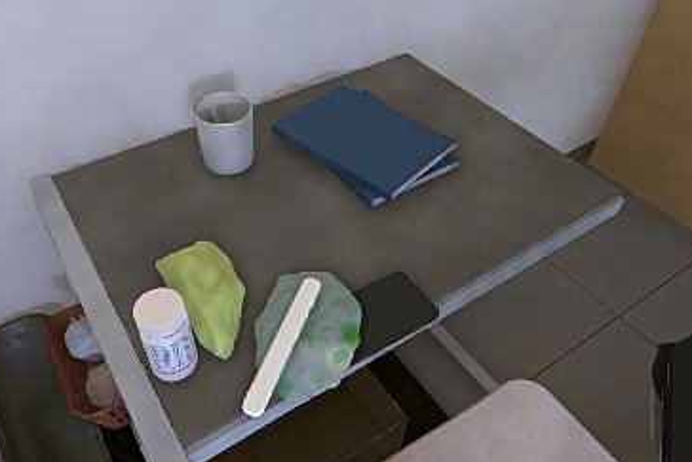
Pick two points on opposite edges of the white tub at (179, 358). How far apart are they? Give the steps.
True size ≈ 4.3 cm
Edges: (148, 359), (194, 344)
Size in pixels = √((194 − 148)² + (359 − 344)²) = 48 px
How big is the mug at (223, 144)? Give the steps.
True size ≈ 11.1 cm
Edges: (223, 91), (223, 174)
Size in pixels = 174 − 91 = 83 px
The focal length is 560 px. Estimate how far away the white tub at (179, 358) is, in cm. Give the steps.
Depth = focal length × true size ÷ size in pixels = 560 × 4.3 ÷ 48 = 50.2 cm
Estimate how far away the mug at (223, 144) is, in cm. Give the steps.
Depth = focal length × true size ÷ size in pixels = 560 × 11.1 ÷ 83 = 74.9 cm
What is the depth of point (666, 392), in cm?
42.9
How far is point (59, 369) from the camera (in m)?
0.715
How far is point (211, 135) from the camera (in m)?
0.711
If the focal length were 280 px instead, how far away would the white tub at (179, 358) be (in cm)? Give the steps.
Depth = focal length × true size ÷ size in pixels = 280 × 4.3 ÷ 48 = 25.1 cm
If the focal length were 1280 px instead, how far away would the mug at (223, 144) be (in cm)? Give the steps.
Depth = focal length × true size ÷ size in pixels = 1280 × 11.1 ÷ 83 = 171.2 cm
